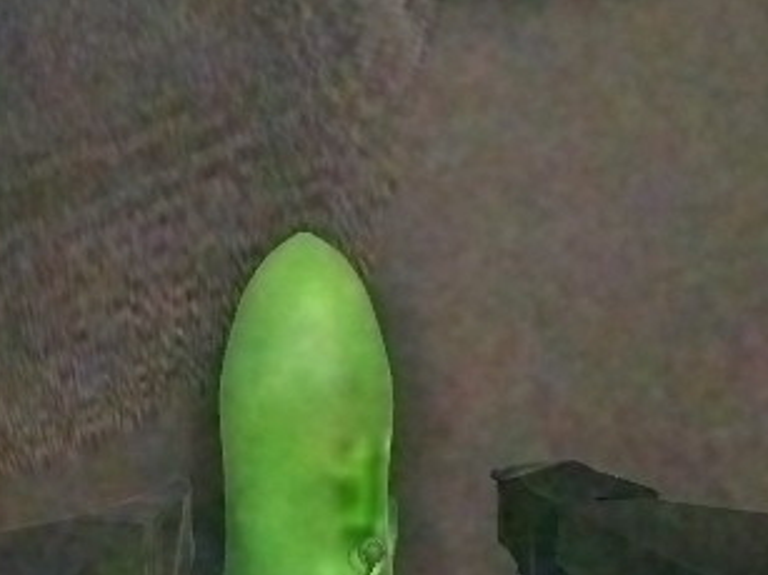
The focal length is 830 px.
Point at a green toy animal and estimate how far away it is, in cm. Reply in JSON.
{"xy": [331, 438], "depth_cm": 12.7}
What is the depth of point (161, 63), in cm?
16.8
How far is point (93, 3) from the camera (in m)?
0.169
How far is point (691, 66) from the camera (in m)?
0.189
